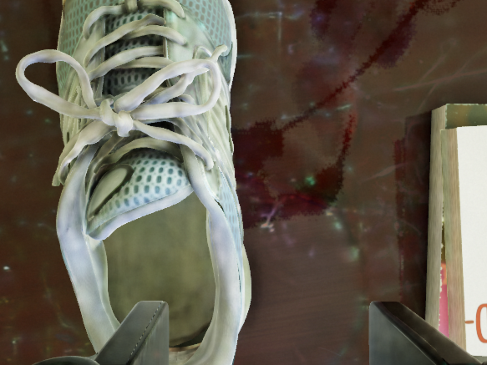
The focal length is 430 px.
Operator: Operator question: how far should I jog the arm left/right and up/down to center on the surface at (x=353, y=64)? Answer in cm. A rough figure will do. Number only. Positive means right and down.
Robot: (7, -12)
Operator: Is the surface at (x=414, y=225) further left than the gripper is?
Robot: no
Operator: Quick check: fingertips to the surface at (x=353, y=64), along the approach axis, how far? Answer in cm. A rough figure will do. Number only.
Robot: 17
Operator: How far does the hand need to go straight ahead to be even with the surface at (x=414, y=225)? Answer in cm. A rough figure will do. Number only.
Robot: 17
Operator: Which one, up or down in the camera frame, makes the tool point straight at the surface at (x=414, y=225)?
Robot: up
